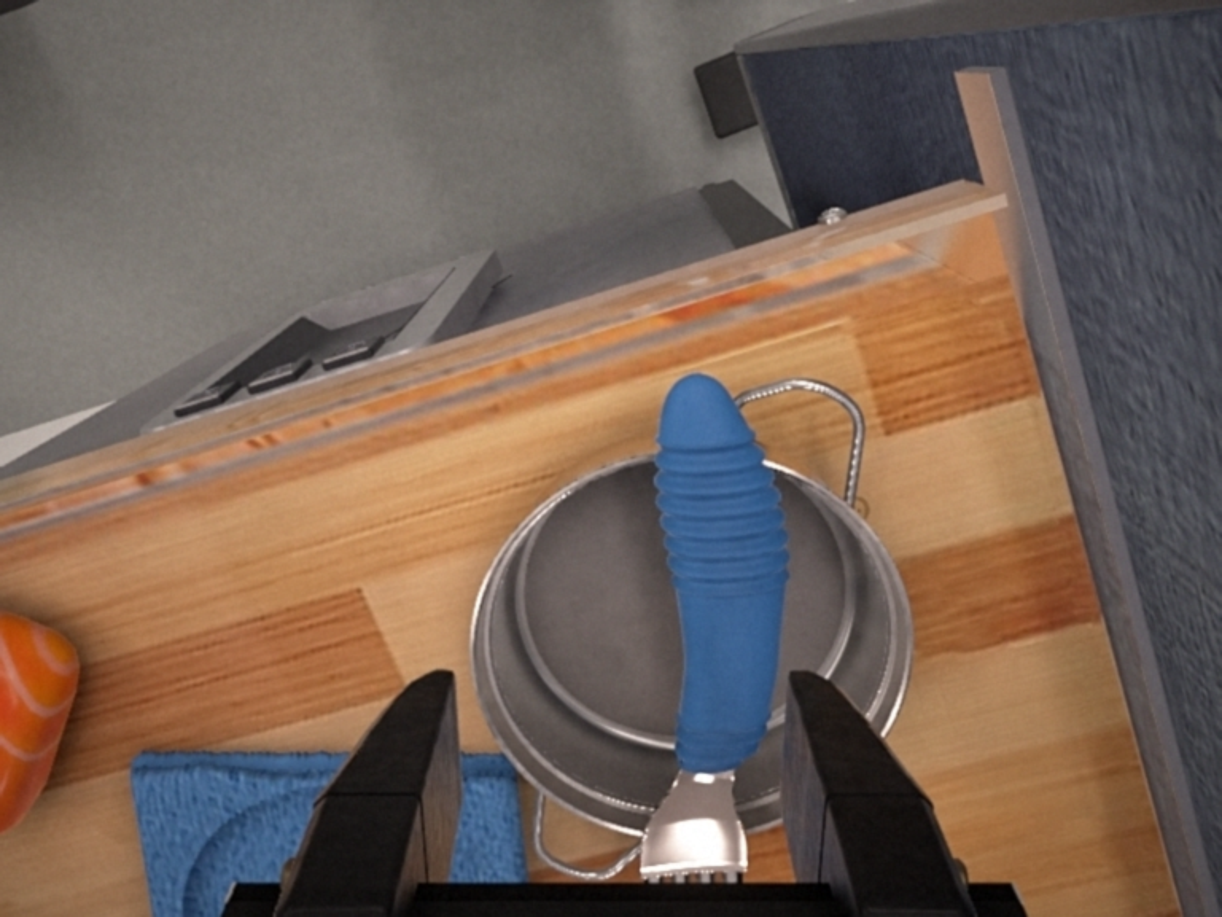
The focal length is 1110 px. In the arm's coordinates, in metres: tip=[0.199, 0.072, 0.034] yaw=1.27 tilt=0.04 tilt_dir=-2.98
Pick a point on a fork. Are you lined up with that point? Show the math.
Fork: pixel (713, 714)
Going straight down, the gripper lands at: (624, 509)
Error right in the image: about 0.020 m
Error up in the image: about -0.030 m
Image right, in the arm's axes = (cos(yaw), sin(yaw)) = (cos(1.27), sin(1.27)) = (0.296, 0.955)
Image up, in the arm's axes = (-sin(yaw), cos(yaw)) = (-0.955, 0.296)
Move = error right * image right + error up * image up = 0.020 * (0.296, 0.955) + (-0.030) * (-0.955, 0.296) = (0.035, 0.010) m
New position = tip + move = (0.199, 0.072) + (0.035, 0.010) = (0.234, 0.082) m
Distance to move = sqrt(0.035^2 + 0.010^2) = 0.036 m
Lined up (within 0.02 m)? 0.036 >= 0.02, so no
